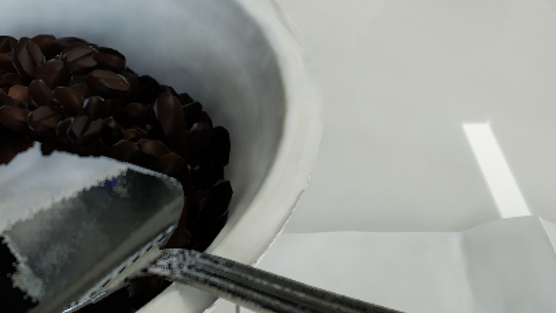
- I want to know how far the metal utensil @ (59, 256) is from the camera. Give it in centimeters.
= 13.1
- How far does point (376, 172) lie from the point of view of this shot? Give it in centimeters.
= 20.8
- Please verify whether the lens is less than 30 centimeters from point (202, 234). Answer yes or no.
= yes
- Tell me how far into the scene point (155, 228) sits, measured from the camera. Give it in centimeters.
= 13.3
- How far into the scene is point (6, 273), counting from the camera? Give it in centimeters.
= 12.9
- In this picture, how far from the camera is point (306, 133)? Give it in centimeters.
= 13.2
